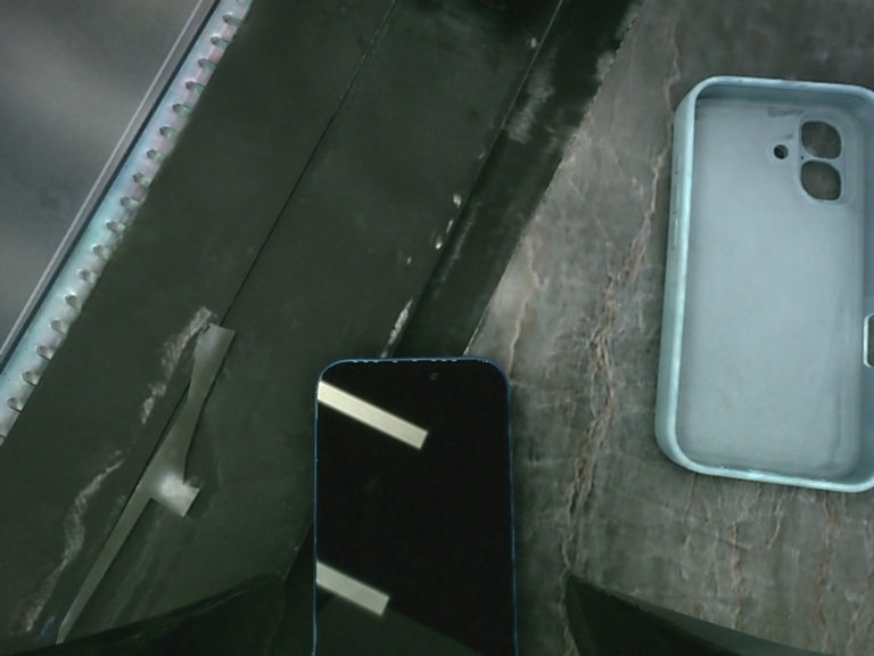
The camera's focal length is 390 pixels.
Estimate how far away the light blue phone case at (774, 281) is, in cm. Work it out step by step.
Real size ≈ 15.5 cm
Endpoints: (762, 480), (788, 80)
Size in pixels = √((788 − 762)² + (480 − 80)²) = 401 px
Distance from the camera = focal length × real size ÷ size in pixels = 390 × 15.5 ÷ 401 = 15.1 cm
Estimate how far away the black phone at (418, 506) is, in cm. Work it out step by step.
Real size ≈ 7.0 cm
Endpoints: (314, 506), (513, 506)
Size in pixels = 513 − 314 = 199 px
Distance from the camera = focal length × real size ÷ size in pixels = 390 × 7.0 ÷ 199 = 13.7 cm
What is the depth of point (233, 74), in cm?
16.0
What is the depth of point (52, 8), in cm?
16.1
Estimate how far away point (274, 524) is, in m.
0.14
